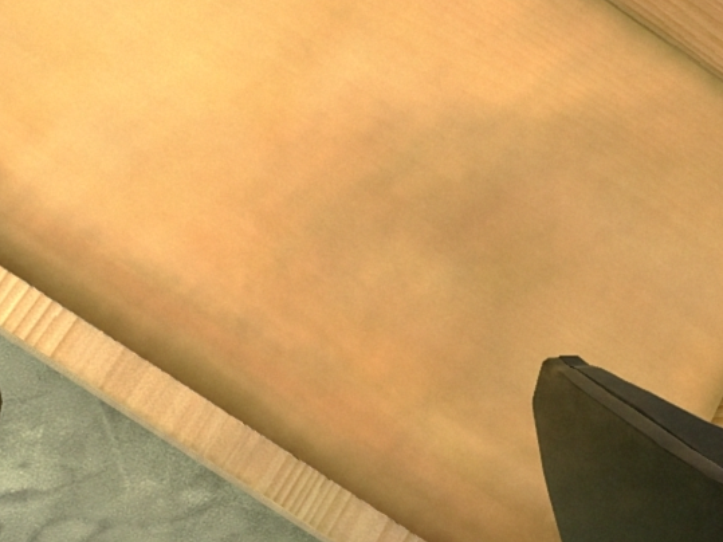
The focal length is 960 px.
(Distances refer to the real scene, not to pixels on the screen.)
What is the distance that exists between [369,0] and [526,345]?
0.441 ft

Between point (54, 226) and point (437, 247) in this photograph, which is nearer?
point (54, 226)

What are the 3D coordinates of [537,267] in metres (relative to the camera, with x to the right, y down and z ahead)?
(0.062, -0.001, 0.342)

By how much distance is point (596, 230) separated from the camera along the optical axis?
35.0 cm

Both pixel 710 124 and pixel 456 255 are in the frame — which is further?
pixel 710 124

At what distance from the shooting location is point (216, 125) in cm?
32.4

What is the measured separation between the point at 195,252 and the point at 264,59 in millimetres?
73

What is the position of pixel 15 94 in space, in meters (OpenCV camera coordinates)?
(-0.113, -0.058, 0.310)

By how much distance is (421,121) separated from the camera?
1.123 ft

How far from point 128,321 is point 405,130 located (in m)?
0.117

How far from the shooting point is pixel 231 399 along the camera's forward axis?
1.011 ft

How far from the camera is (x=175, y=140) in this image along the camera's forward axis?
1.050 feet

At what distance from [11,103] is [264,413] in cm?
13.1

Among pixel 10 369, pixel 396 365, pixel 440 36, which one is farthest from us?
pixel 440 36

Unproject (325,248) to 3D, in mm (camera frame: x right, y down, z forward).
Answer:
(-12, -7, 325)

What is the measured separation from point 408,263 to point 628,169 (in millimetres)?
92

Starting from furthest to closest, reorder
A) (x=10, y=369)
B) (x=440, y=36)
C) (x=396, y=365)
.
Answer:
1. (x=440, y=36)
2. (x=396, y=365)
3. (x=10, y=369)

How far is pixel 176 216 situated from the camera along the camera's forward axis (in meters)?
0.315

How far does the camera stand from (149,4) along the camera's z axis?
1.072ft

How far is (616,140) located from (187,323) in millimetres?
171

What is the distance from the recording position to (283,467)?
260 mm

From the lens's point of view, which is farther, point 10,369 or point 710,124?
point 710,124

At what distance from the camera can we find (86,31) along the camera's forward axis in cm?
32.0
